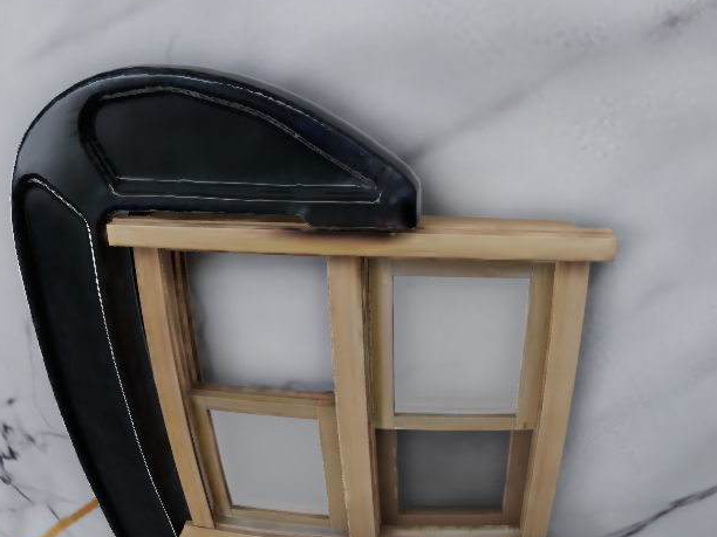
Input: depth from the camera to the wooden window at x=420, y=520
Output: Approximately 187 millimetres.
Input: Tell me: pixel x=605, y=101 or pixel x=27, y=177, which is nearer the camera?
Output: Closer: pixel x=605, y=101
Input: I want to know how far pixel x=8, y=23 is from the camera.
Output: I'd say 149 millimetres.
